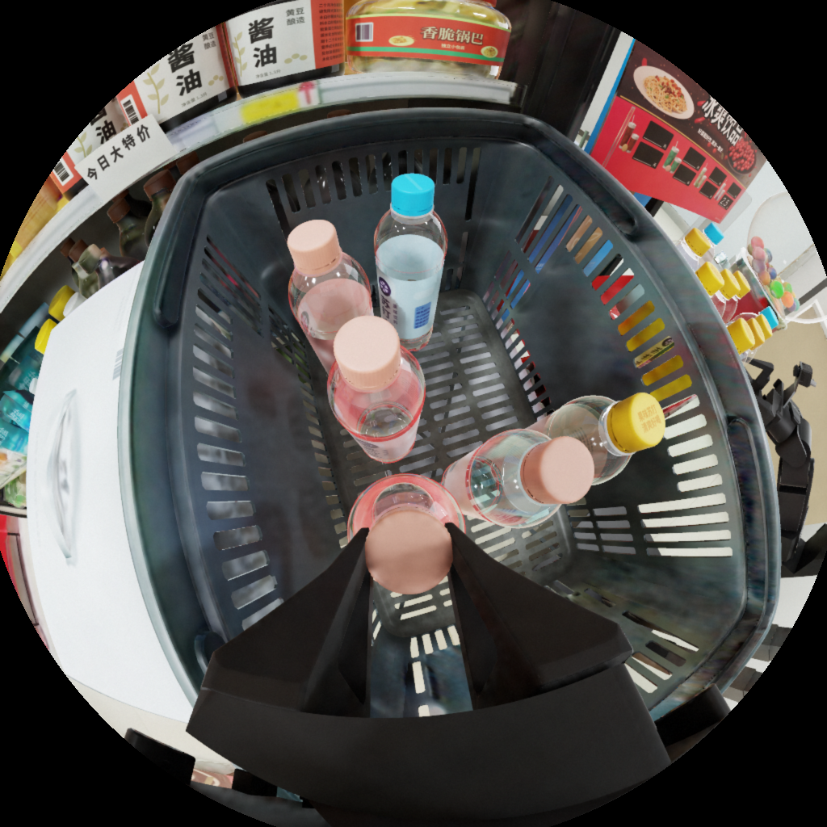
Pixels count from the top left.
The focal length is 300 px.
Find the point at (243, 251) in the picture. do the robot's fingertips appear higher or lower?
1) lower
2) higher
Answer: 1
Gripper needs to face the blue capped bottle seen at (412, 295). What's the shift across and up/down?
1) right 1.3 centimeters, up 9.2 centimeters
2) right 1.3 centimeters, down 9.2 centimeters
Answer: 1
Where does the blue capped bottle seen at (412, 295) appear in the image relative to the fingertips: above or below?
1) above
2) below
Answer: 1
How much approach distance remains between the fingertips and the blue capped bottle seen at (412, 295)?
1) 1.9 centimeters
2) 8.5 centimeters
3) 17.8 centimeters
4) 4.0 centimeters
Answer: 3
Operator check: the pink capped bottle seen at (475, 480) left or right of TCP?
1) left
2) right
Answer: 2
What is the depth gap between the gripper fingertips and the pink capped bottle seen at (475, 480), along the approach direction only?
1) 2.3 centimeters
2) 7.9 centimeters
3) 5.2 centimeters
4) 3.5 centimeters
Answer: 3
